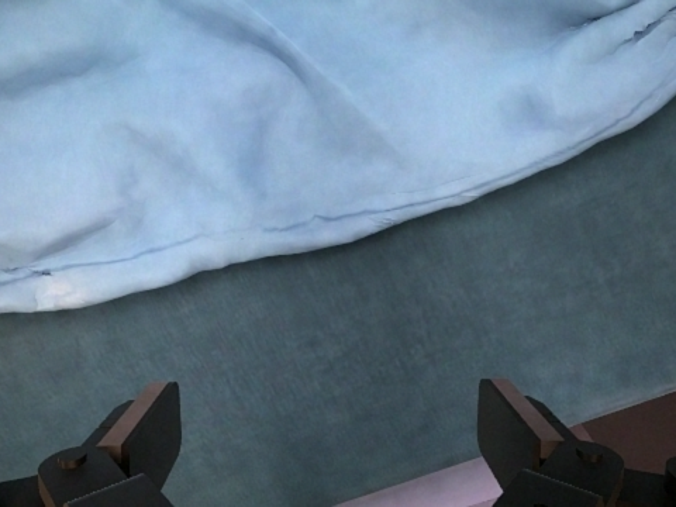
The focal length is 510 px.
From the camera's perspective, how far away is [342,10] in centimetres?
21.6

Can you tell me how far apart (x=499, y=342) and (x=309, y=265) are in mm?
103

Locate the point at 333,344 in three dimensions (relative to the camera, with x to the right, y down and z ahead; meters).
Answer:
(-0.003, 0.048, 0.266)

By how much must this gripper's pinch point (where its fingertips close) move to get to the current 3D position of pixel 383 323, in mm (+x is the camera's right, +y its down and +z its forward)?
(26, -8, 111)

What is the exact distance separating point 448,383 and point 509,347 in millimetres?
36

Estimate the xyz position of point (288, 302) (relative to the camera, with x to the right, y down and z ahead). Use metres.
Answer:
(-0.026, 0.026, 0.265)

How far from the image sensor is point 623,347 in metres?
0.248

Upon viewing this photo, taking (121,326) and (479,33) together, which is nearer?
(479,33)

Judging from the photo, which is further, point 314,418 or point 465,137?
point 314,418

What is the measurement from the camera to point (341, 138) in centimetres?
23.2

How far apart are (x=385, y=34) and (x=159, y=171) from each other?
0.409 feet

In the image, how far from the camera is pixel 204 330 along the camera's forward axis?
274mm

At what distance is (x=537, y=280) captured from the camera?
0.812 ft

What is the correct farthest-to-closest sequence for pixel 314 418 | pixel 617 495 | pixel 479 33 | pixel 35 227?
pixel 314 418 > pixel 35 227 > pixel 479 33 > pixel 617 495

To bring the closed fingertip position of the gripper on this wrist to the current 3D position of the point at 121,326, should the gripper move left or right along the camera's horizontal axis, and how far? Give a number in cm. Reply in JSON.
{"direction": "left", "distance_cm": 11.8}

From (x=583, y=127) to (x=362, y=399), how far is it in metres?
0.168

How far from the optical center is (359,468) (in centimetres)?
27.7

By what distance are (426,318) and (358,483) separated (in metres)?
0.102

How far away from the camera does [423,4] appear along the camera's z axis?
0.713 ft

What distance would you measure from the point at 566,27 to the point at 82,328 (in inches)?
11.17

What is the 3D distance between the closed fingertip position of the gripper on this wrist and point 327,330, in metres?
0.115

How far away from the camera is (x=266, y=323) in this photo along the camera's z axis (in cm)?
26.9

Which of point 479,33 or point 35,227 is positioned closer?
point 479,33

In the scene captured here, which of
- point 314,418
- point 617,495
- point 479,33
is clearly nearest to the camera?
point 617,495

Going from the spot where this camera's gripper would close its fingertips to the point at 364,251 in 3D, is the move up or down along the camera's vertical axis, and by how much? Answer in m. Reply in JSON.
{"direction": "up", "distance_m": 0.045}

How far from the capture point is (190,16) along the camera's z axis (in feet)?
0.752

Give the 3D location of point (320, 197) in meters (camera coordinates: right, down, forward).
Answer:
(-0.009, -0.027, 0.242)
